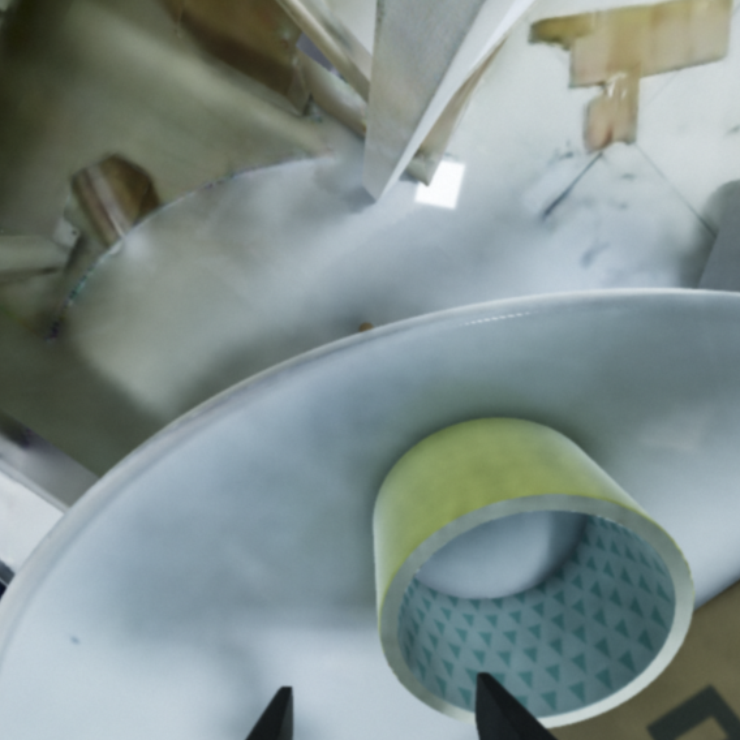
Are the camera and pixel (183, 624) separated by more than 9 centimetres? Write 1 for yes and 0 for no.
1

Let me check the distance from pixel (283, 666) to pixel (183, 624). [cm] Number only.
4.8

Checking: how far is pixel (718, 12) from pixel (668, 327) (cm)? Number only.
79.9

Is it pixel (283, 666) or pixel (641, 599) that's farther from the camera?
pixel (283, 666)

Could you estimate how far pixel (718, 12) is from the camera (cm)? Number only.
61.2

What's the camera depth reading for pixel (74, 689) (cm)? Number only.
18.5

